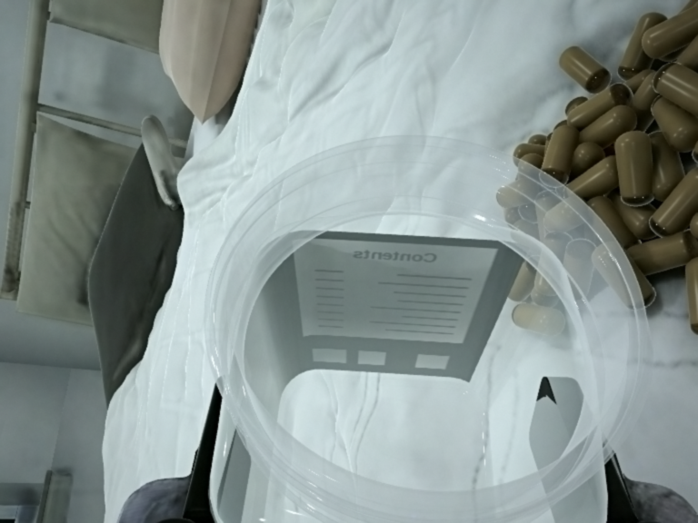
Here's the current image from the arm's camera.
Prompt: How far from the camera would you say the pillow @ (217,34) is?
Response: approx. 1.11 m

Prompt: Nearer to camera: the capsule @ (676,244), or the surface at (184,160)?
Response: the capsule @ (676,244)

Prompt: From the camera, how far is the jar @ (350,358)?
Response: approx. 0.18 m

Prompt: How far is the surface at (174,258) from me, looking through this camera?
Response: approx. 1.24 m

